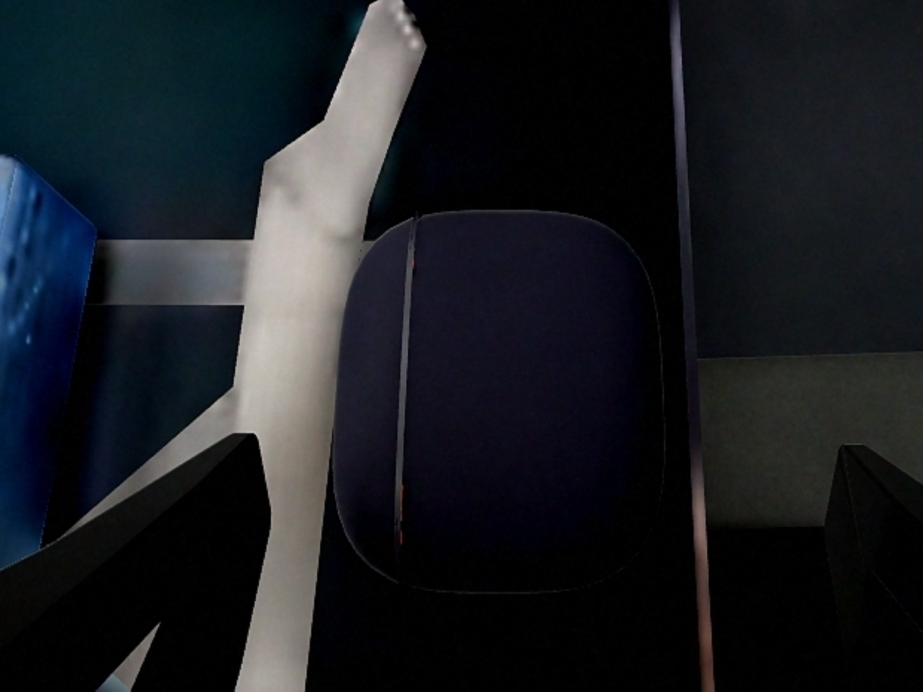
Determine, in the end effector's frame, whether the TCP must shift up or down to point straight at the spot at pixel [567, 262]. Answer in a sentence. In the end effector's frame, the vertical direction toward the spot at pixel [567, 262] is up.
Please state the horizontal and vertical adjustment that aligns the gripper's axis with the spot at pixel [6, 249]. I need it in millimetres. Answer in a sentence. To line the gripper up with the spot at pixel [6, 249] in its own frame, it should move 78 mm left and 13 mm up.
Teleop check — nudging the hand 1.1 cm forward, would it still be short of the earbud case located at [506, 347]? yes
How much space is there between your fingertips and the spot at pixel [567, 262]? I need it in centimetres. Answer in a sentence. Measured at the fingertips, my distance to the spot at pixel [567, 262] is 3.6 cm.
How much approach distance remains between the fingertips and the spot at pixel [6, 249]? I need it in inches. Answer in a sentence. The approach-axis offset between the TCP and the spot at pixel [6, 249] is 1.3 in.
